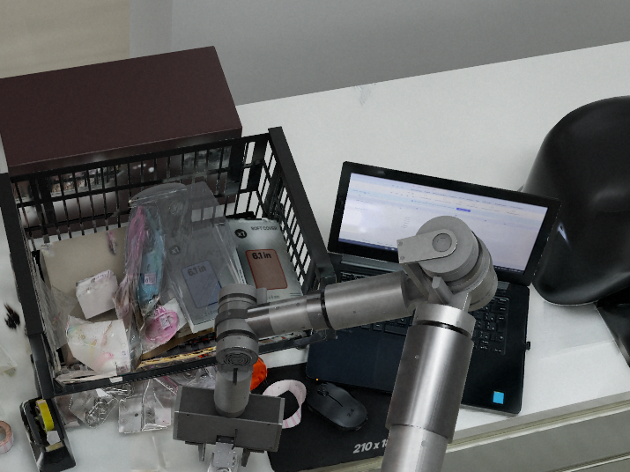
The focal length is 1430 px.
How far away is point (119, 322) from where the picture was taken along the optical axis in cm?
207.6

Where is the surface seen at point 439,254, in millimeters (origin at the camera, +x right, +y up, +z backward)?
(147, -21, -1695)

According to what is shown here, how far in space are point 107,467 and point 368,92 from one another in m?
0.88

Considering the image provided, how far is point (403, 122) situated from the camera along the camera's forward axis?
8.467 ft

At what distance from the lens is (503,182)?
252.3 centimetres

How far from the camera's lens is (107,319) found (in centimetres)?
214.9

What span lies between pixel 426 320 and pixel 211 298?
1.656 feet

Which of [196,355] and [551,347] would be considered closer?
[196,355]

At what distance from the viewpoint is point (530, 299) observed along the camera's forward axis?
2.38 metres

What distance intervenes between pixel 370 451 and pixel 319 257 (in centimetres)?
32.6

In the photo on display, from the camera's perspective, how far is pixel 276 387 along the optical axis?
2.22 meters

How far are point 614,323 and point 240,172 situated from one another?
26.27 inches

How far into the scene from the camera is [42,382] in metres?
1.99

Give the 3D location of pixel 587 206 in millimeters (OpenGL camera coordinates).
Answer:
(423, 46, -2219)

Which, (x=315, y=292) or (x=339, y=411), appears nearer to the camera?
(x=315, y=292)

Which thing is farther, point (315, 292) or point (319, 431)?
point (319, 431)

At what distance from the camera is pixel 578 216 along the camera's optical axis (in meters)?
2.24
